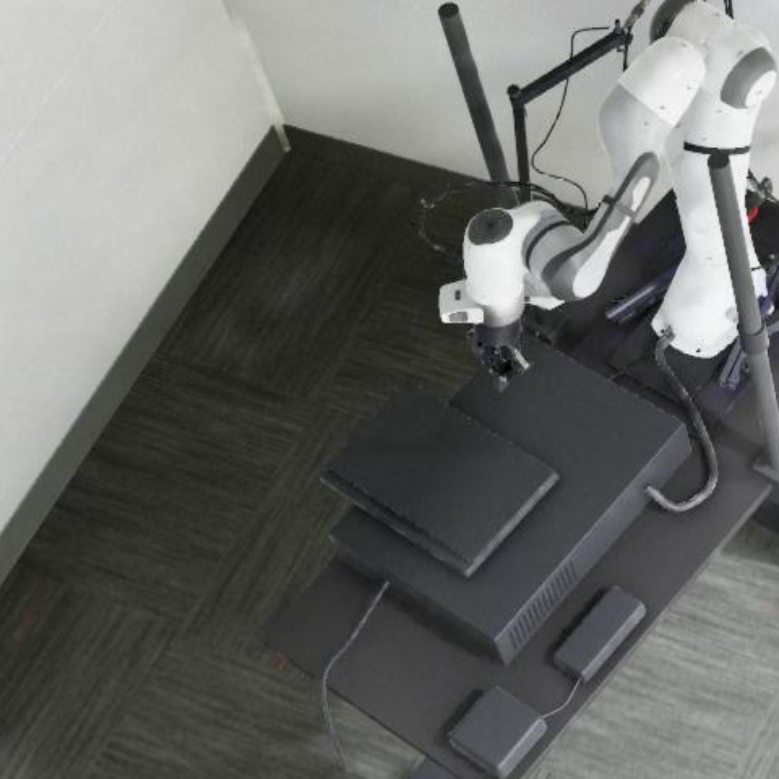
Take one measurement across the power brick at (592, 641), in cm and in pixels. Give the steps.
Real span ≈ 16.0 cm
Opposite edges: (567, 671), (631, 597)
Span in pixels = √((631 − 567)² + (671 − 597)²) = 98 px
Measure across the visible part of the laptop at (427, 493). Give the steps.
Real span ≈ 23.5 cm
Opposite edges: (401, 533), (475, 422)
Span in pixels = √((475 − 401)² + (533 − 422)²) = 133 px
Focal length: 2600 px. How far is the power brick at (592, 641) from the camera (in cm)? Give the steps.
Distance = focal length × real span ÷ span in pixels = 2600 × 16.0 ÷ 98 = 424.5 cm
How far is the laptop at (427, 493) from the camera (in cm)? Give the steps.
Distance = focal length × real span ÷ span in pixels = 2600 × 23.5 ÷ 133 = 459.4 cm
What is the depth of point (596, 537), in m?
4.267
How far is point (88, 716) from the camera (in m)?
5.392
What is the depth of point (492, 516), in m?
4.263
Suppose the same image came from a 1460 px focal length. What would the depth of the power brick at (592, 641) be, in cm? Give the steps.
Distance = focal length × real span ÷ span in pixels = 1460 × 16.0 ÷ 98 = 238.4 cm
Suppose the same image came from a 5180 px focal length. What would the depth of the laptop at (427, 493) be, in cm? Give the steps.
Distance = focal length × real span ÷ span in pixels = 5180 × 23.5 ÷ 133 = 915.3 cm
